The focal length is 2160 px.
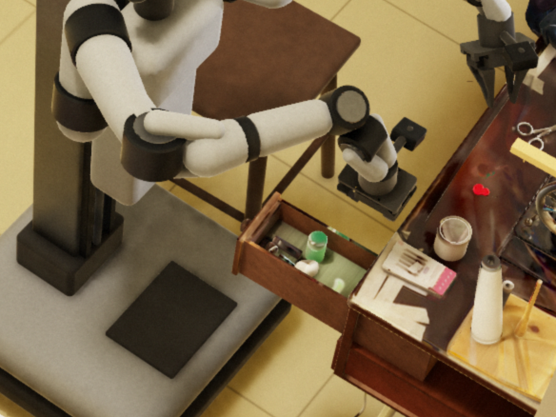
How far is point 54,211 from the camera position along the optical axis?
3.73m

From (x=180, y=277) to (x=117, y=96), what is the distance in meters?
0.96

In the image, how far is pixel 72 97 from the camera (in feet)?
10.37

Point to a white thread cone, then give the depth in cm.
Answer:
(485,296), 315.5 cm

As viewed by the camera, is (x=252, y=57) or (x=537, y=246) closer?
(x=537, y=246)

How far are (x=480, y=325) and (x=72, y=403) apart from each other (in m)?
0.88

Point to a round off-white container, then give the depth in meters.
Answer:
(456,253), 3.287 meters

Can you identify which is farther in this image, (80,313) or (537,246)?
(80,313)

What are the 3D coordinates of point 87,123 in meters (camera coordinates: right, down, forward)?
(-0.281, -0.126, 3.184)

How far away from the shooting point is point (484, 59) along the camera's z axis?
10.821 feet

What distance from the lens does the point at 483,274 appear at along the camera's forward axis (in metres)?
3.14

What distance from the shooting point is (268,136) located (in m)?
2.97

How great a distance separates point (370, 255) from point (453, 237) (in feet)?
0.49

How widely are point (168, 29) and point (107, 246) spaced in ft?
2.45

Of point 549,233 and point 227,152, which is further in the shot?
point 549,233

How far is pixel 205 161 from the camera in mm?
2932

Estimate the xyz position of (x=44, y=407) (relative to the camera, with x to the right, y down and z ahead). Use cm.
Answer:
(-41.3, 35.3, 382.3)

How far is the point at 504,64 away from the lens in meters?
3.29

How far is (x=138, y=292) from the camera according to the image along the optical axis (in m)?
3.87
